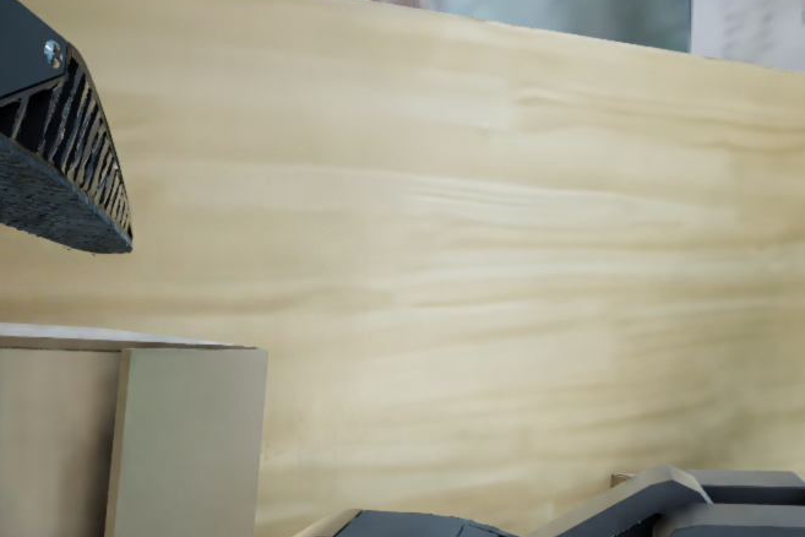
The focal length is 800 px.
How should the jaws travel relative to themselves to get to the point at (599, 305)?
right: 14.1 cm, then up: 5.9 cm, then forward: 21.1 cm
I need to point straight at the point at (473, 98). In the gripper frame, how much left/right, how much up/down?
right: 7.9 cm, then up: 14.7 cm
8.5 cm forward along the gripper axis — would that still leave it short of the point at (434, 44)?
yes
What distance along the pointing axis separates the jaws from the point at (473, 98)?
15.5 cm
